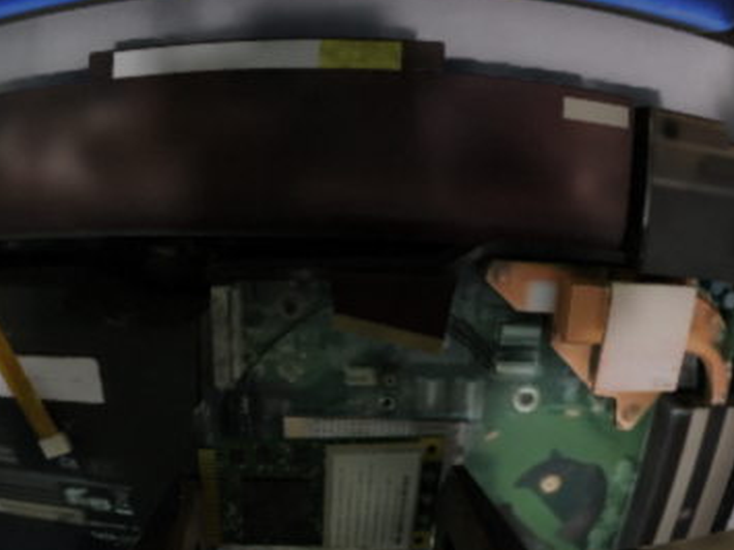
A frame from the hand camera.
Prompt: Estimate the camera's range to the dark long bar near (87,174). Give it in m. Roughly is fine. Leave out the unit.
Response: 0.14

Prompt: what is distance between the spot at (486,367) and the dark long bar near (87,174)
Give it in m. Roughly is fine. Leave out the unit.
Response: 0.12

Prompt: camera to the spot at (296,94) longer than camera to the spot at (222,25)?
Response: nope

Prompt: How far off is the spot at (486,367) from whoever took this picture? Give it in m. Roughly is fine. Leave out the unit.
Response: 0.16

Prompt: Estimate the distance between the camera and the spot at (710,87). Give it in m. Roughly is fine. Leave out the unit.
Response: 0.16

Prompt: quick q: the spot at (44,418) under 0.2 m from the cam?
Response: yep

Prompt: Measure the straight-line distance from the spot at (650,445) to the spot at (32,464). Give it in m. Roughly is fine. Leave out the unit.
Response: 0.21

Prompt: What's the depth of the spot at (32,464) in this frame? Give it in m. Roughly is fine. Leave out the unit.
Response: 0.15

